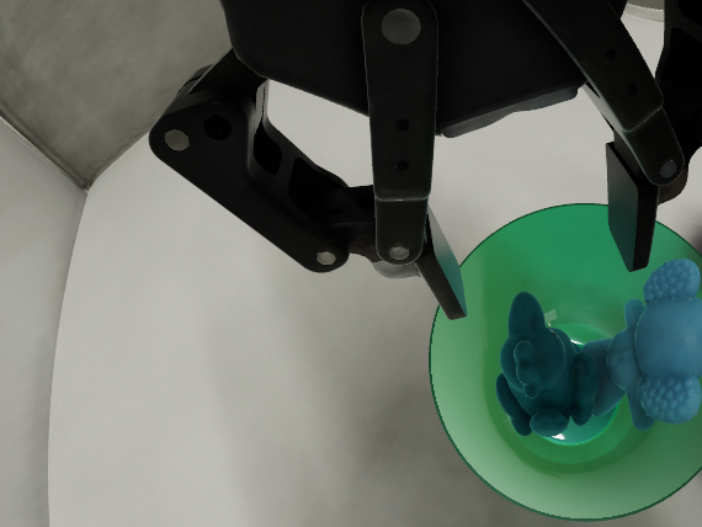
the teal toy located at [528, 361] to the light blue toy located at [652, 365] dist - 6 centimetres
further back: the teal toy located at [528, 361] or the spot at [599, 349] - the spot at [599, 349]
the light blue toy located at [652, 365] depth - 14 centimetres
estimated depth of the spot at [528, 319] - 17 centimetres
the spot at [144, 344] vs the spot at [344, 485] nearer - the spot at [344, 485]
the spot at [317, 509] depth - 23 centimetres
